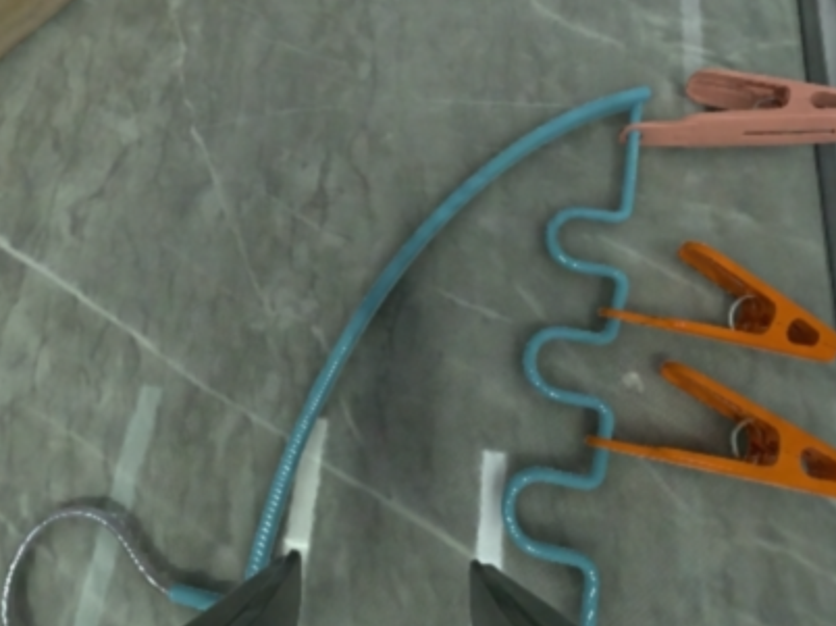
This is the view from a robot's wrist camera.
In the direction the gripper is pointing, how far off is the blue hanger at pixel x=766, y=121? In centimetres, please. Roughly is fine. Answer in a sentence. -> The fingertips would draw level with the blue hanger at pixel x=766, y=121 after a forward move of 9 centimetres.
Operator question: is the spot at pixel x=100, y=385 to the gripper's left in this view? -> yes
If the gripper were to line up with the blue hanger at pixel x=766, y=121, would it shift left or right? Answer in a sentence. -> To reach the blue hanger at pixel x=766, y=121, the hand has to go right.
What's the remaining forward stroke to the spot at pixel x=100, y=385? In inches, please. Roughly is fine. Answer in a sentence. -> The fingertips would draw level with the spot at pixel x=100, y=385 after a forward move of 3 inches.
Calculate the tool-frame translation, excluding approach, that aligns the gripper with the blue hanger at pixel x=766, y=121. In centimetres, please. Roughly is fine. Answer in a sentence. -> To line the gripper up with the blue hanger at pixel x=766, y=121 in its own frame, it should move 14 centimetres to the right and 9 centimetres up.
